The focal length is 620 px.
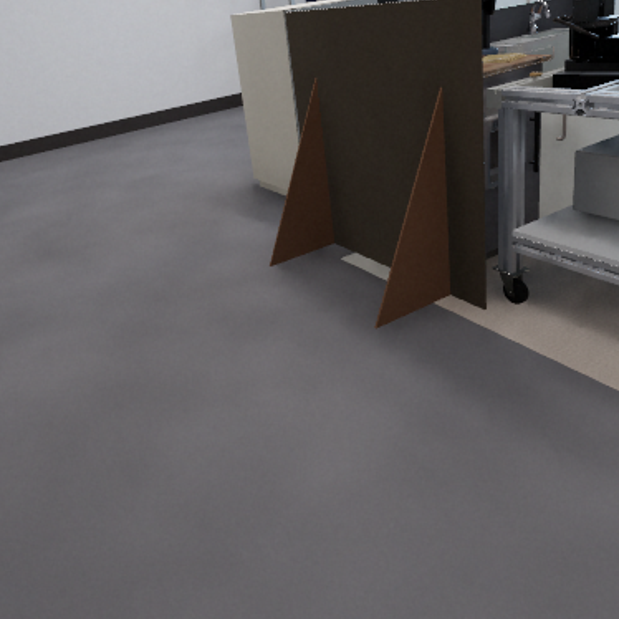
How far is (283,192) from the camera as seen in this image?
7.977 ft

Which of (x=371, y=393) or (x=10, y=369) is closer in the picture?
(x=371, y=393)

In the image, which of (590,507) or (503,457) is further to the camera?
(503,457)

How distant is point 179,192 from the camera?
262.7cm

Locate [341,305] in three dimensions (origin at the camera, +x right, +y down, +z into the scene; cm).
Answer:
(7.7, -1.7, 159.2)

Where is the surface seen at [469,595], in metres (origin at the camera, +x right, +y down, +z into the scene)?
(0.202, 0.362, 0.880)

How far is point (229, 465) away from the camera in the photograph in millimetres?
1123

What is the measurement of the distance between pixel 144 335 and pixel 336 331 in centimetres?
48.4

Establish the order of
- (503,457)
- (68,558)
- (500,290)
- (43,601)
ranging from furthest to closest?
(500,290) > (503,457) > (68,558) > (43,601)

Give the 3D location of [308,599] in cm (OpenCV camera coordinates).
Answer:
(-0.6, 38.1, 88.9)

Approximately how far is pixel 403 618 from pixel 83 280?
4.624ft

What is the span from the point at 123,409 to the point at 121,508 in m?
0.277

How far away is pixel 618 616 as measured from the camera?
842 millimetres

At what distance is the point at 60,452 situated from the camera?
3.908 feet

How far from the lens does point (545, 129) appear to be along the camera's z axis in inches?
66.99

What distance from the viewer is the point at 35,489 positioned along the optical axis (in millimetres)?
1112

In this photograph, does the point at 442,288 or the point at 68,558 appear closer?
the point at 68,558

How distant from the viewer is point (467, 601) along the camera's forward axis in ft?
2.860

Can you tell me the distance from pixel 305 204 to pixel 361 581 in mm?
1153

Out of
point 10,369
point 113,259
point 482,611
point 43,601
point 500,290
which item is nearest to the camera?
point 482,611

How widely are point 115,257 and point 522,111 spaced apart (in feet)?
4.431

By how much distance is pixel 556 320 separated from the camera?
143.6 cm

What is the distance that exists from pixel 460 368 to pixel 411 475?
1.052 feet
